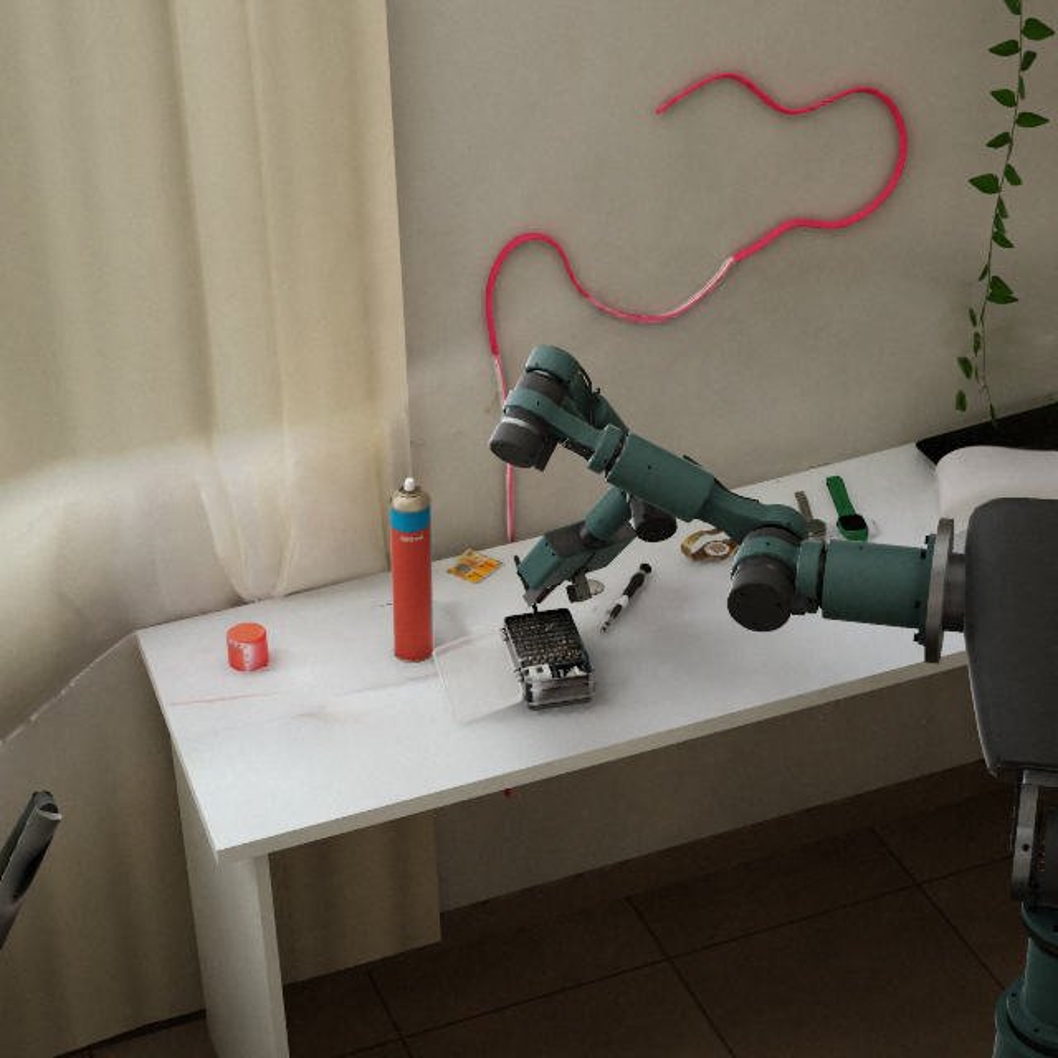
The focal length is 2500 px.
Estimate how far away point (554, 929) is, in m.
4.05
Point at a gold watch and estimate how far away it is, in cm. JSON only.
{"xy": [705, 554], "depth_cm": 358.5}
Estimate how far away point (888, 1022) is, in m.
3.85
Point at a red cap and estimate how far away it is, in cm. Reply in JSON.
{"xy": [248, 652], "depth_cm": 336.8}
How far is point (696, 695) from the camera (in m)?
3.31
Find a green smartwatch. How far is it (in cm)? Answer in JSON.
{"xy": [848, 521], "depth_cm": 363.9}
